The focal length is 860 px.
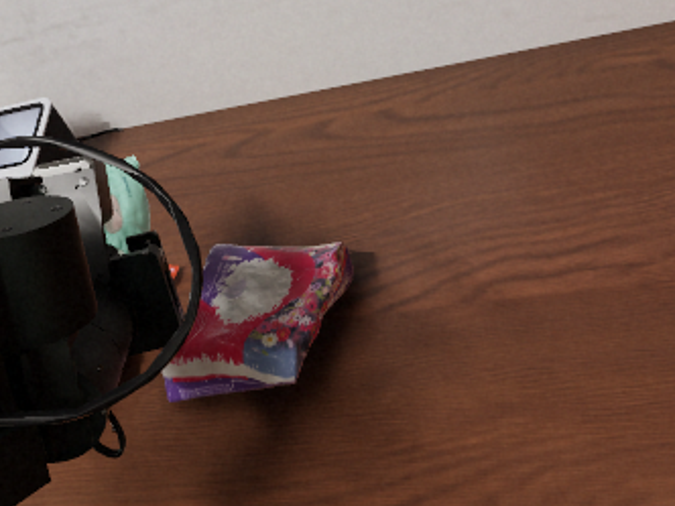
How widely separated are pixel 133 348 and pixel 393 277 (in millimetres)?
235

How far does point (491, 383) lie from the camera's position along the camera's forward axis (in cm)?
59.4

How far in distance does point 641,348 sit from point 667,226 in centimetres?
11.9

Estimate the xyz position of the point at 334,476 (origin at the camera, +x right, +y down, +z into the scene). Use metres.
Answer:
(-0.002, 0.145, 0.581)

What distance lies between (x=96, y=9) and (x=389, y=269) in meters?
0.485

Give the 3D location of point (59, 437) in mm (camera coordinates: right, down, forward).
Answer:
(-138, 91, 441)

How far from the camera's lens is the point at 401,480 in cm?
56.2

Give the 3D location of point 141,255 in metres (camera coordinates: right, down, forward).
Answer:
(-0.118, 0.001, 0.523)

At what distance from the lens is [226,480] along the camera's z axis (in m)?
0.608

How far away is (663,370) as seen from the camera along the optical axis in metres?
0.556

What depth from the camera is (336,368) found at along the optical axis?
0.650m

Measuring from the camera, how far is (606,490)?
0.512 meters

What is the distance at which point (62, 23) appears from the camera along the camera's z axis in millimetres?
966

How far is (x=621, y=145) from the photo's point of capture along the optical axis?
28.76 inches

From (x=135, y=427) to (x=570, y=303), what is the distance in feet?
1.112

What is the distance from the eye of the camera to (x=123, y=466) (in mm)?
648

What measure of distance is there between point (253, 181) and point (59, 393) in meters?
0.464

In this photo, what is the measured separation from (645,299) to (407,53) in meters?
0.426
